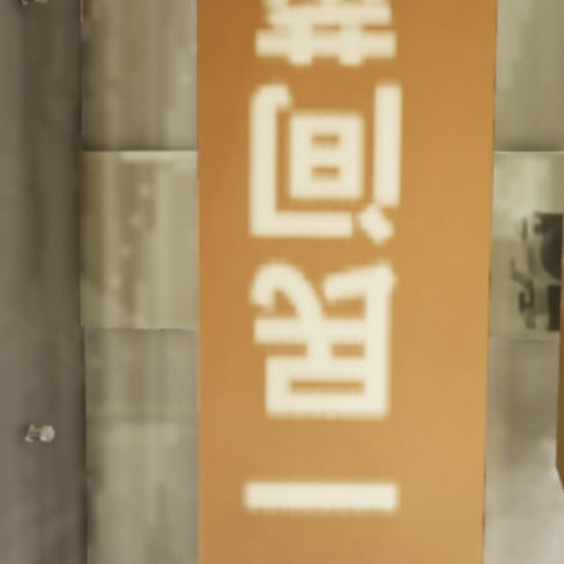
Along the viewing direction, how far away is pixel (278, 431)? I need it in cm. 13.5 centimetres
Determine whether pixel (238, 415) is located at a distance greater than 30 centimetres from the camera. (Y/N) N
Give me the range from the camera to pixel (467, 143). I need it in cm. 13.1 centimetres
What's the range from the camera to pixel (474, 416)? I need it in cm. 13.4 centimetres
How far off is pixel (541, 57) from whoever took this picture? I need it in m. 0.374 metres
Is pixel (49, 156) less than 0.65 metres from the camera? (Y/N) Y
